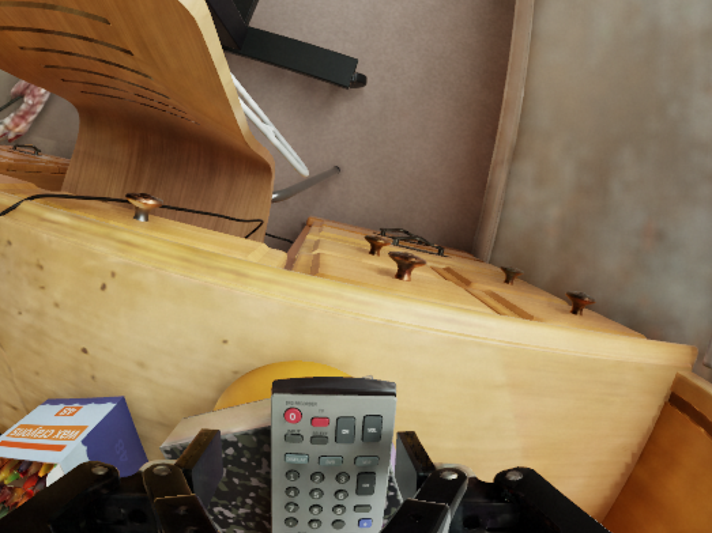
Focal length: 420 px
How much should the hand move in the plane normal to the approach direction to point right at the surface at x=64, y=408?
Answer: 17.0 centimetres left, 2.9 centimetres down
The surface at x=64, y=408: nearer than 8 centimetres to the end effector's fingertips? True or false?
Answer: False
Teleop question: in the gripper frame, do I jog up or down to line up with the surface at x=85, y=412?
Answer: Down
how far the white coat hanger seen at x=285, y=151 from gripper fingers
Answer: 26.2 centimetres
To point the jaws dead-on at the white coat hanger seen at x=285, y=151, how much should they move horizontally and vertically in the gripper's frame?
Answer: 2.7 centimetres left, 17.3 centimetres up
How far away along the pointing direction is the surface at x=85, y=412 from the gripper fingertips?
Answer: 7.2 centimetres
